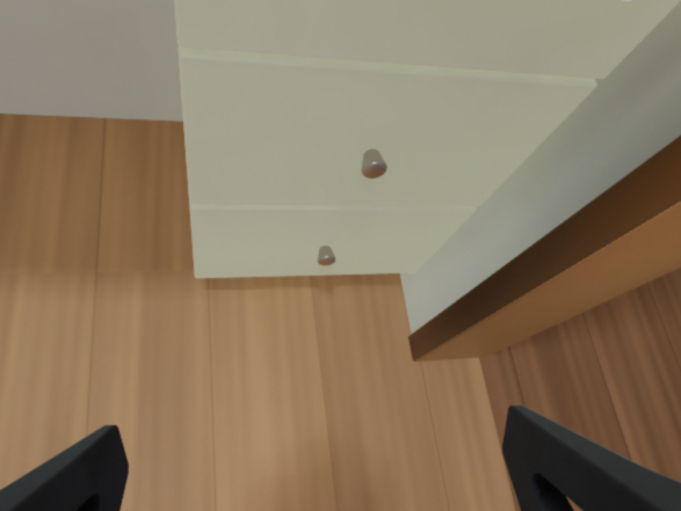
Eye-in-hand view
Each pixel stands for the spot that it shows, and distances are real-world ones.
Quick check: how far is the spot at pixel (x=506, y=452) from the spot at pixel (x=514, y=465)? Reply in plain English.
Just about 0.5 cm.
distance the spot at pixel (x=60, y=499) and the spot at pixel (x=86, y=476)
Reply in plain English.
It's about 0.9 cm.
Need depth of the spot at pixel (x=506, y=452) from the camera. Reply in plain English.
Its depth is about 11.2 cm.
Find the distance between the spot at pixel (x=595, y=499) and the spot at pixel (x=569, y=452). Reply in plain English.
That's roughly 0.9 cm.
